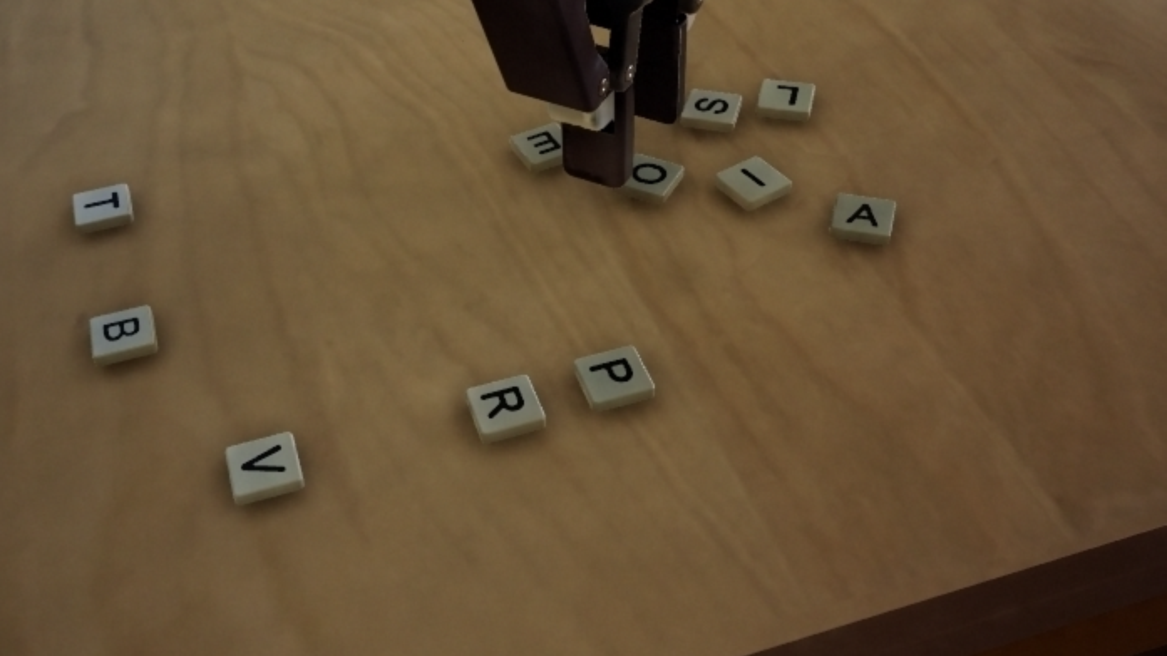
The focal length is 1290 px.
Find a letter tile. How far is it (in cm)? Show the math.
Pixel: (878, 225)
Opposite edges: (832, 214), (892, 223)
Apparent size = √((892 − 832)² + (223 − 214)²) = 61 px
True size ≈ 1.9 cm
Distance = focal length × true size / apparent size = 1290 × 1.9 / 61 = 40.2 cm
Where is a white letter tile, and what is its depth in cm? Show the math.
Pixel: (277, 471)
Opposite edges: (229, 477), (297, 459)
Apparent size = √((297 − 229)² + (477 − 459)²) = 70 px
True size ≈ 1.8 cm
Distance = focal length × true size / apparent size = 1290 × 1.8 / 70 = 33.2 cm
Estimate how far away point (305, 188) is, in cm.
44.1
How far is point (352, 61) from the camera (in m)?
0.496
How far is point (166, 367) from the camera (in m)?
0.382
